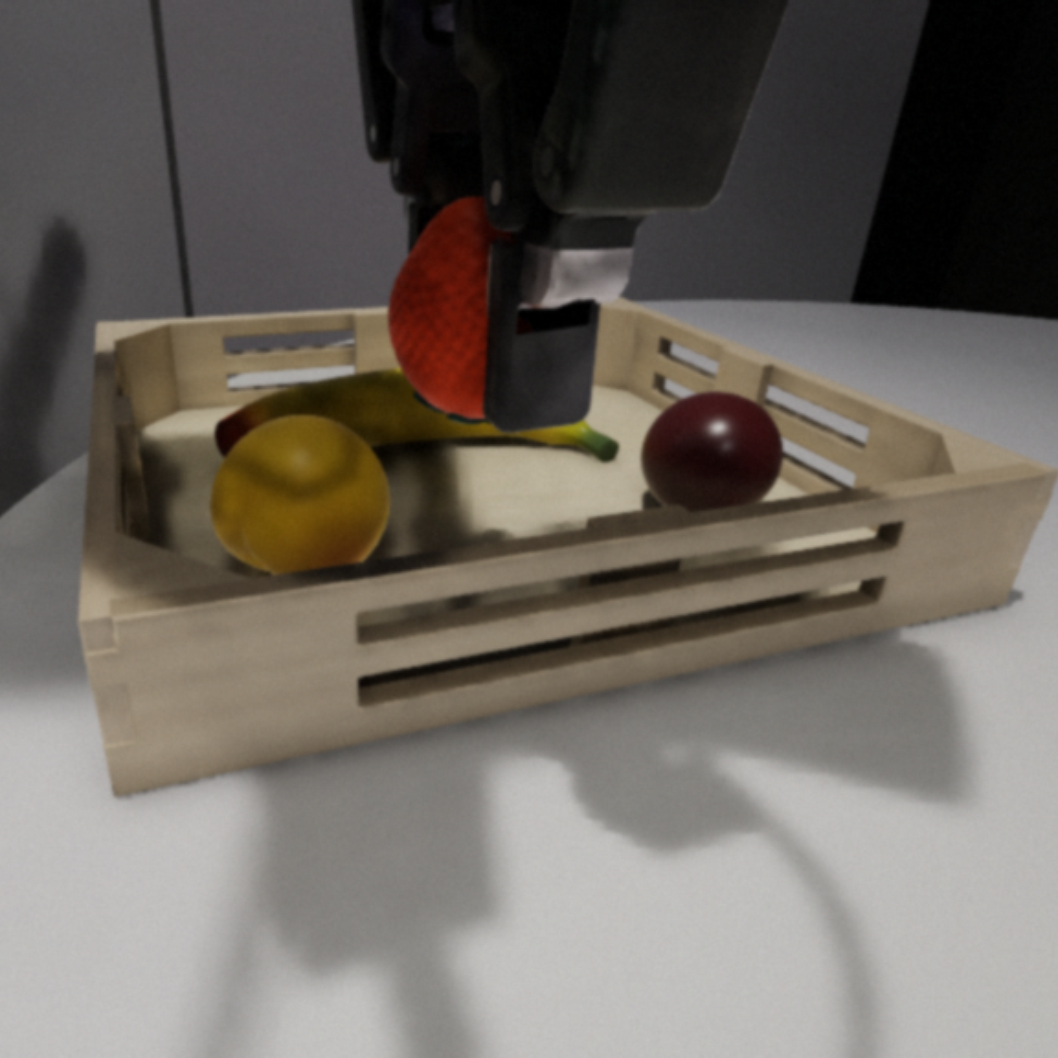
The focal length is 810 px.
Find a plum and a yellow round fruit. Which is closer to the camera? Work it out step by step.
Plum: at (709, 449), depth ≈ 30.4 cm
Yellow round fruit: at (329, 517), depth ≈ 25.4 cm
Compare the depths: 25.4 < 30.4
Answer: yellow round fruit
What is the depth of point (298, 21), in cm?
97.8
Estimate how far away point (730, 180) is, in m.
1.13
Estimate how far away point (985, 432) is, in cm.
44.8
